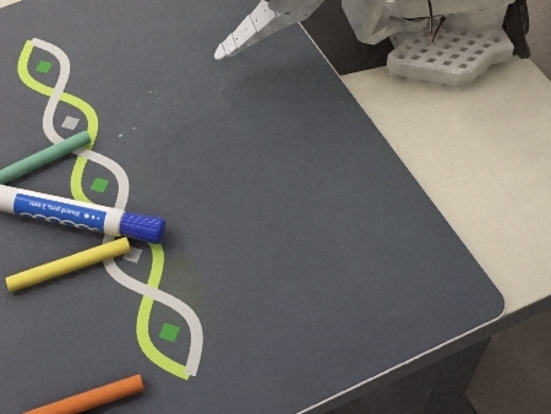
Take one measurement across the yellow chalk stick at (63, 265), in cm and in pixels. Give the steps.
Actual span ≈ 8.0 cm
Edges: (7, 285), (129, 243)
Span in pixels = √((129 − 7)² + (285 − 243)²) = 129 px
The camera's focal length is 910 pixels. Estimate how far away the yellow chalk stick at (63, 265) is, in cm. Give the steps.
Depth = focal length × actual span ÷ span in pixels = 910 × 8.0 ÷ 129 = 56.4 cm
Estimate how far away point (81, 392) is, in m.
0.537
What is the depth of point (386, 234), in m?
0.583
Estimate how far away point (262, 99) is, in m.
0.656
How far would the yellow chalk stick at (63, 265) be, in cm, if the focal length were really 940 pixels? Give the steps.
Depth = focal length × actual span ÷ span in pixels = 940 × 8.0 ÷ 129 = 58.3 cm
